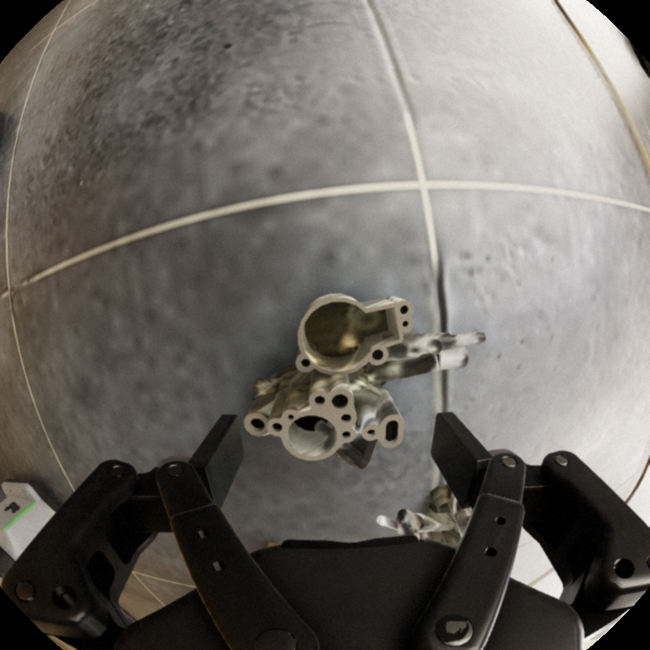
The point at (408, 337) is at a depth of 0.145 m.
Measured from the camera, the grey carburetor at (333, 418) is 0.125 m away.
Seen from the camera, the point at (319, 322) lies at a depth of 0.160 m.
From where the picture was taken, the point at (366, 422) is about 0.129 m away.
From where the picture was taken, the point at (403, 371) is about 0.150 m away.
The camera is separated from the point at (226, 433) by 0.095 m.
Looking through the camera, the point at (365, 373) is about 0.172 m away.
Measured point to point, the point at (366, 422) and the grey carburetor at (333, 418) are 0.017 m apart.
